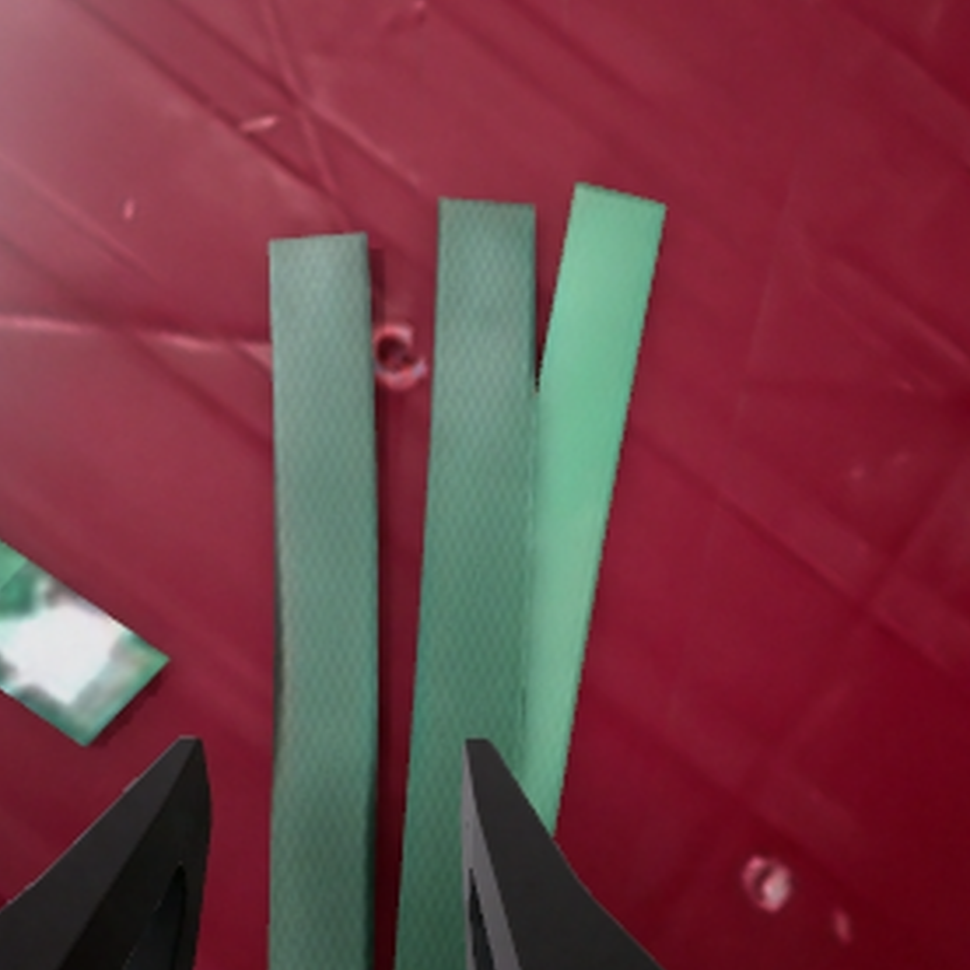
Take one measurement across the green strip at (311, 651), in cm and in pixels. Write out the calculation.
True size: about 1.6 cm
Edges: (273, 651), (378, 651)
Size in the image = 378 - 273 = 105 px
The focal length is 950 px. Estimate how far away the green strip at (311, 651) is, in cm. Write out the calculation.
Depth = focal length * true size / size in the image = 950 * 1.6 / 105 = 14.5 cm
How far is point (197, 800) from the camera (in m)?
0.11
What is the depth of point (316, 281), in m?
0.15
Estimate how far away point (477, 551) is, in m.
0.15
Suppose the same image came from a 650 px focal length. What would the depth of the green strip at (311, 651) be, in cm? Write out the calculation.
Depth = focal length * true size / size in the image = 650 * 1.6 / 105 = 9.9 cm
